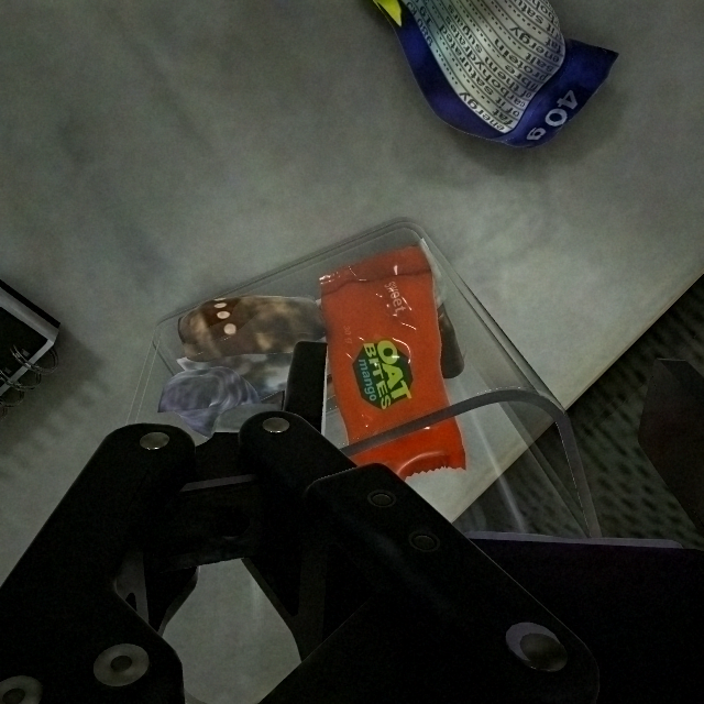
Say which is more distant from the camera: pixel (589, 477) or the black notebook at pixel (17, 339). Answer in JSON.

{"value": "pixel (589, 477)"}

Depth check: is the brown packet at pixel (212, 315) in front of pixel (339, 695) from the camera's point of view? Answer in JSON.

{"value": false}

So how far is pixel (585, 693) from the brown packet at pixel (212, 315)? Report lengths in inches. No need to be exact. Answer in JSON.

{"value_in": 11}

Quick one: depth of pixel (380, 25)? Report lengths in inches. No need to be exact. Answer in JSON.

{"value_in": 11}

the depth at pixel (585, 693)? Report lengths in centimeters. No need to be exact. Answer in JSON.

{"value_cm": 7}

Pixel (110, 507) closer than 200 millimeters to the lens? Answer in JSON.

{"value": true}

